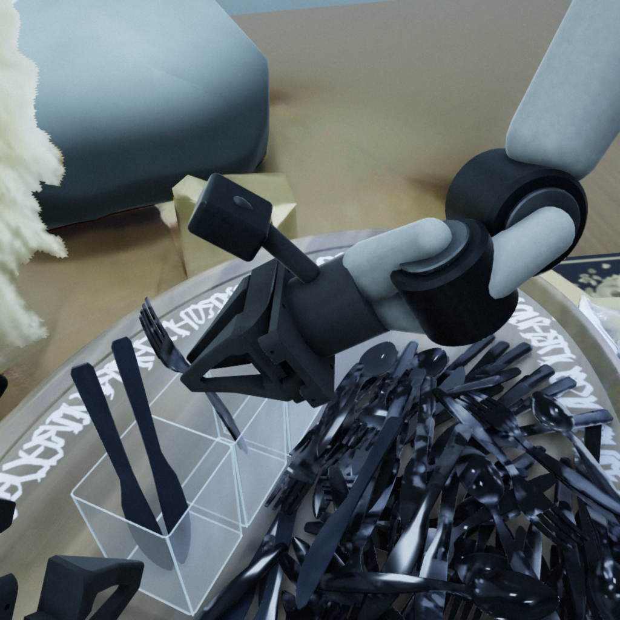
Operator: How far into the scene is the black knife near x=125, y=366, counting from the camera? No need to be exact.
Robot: 41 centimetres.
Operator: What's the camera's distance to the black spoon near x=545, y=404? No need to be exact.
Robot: 54 centimetres.
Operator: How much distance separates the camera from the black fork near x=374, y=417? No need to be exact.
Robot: 52 centimetres.
